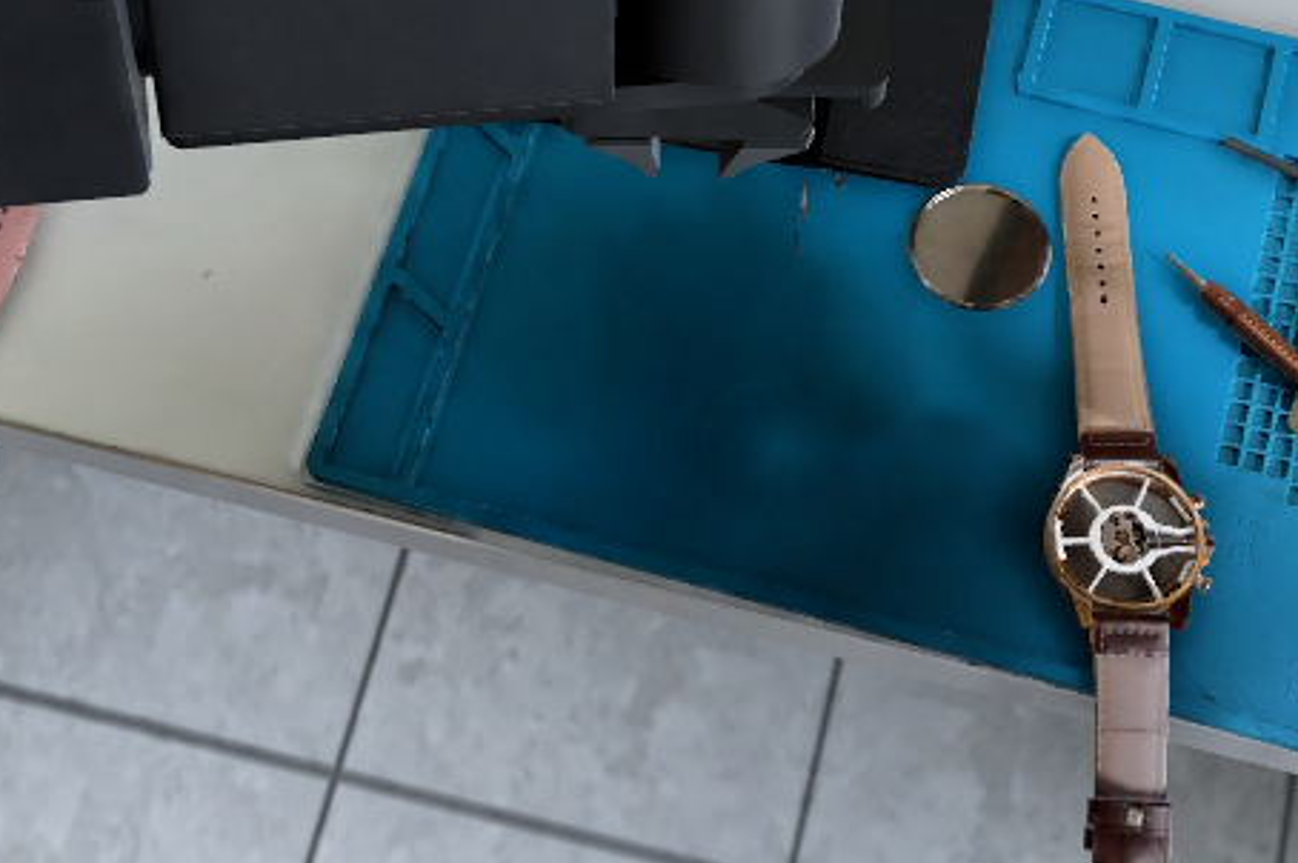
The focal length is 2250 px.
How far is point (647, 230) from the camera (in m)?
0.759
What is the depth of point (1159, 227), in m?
0.756
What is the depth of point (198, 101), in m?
0.482
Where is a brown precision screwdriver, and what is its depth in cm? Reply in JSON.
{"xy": [1270, 350], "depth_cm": 72.9}
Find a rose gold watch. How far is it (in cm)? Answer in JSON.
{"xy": [1093, 172], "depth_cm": 76.0}
